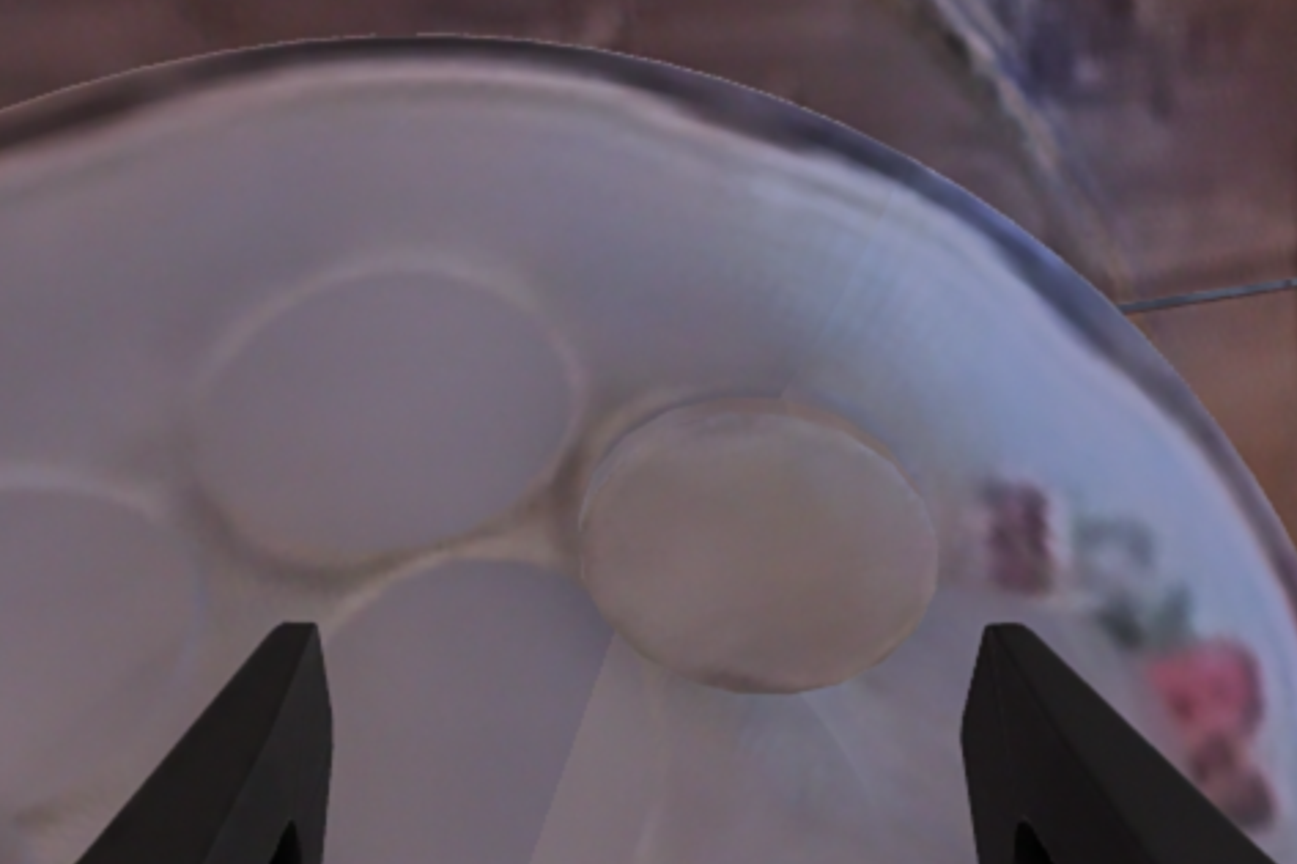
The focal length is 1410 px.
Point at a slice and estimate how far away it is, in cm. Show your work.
Location: (780, 541)
Edges: (578, 545), (937, 545)
Apparent size = 937 − 578 = 359 px
True size ≈ 4.1 cm
Distance from the camera = focal length × true size ÷ apparent size = 1410 × 4.1 ÷ 359 = 16.1 cm
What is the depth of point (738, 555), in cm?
16.0
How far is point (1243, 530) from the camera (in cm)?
16.5
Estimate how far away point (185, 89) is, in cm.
12.8
